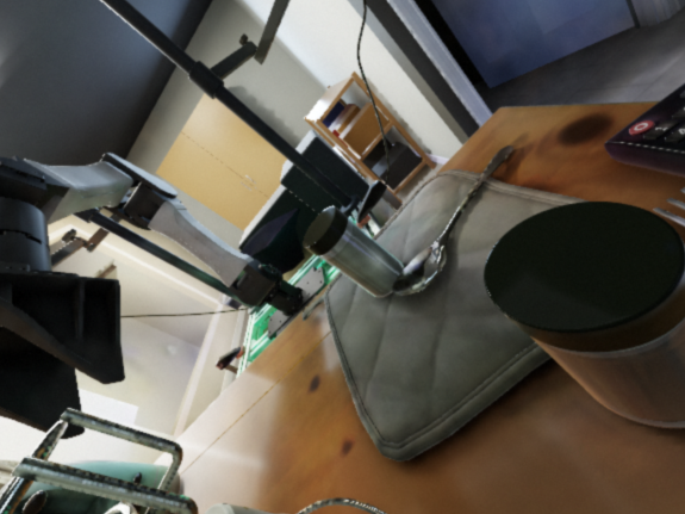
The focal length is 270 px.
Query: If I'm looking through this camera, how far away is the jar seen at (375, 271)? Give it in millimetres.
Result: 237 millimeters
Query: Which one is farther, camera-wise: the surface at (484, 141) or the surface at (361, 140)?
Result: The surface at (361, 140)
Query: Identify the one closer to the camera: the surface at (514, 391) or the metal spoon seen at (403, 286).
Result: The surface at (514, 391)
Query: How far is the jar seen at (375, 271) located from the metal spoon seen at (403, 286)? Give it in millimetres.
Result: 26 millimeters
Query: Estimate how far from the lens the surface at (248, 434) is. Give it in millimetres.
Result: 311 millimeters
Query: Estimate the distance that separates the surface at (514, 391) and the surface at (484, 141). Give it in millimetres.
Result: 247 millimeters
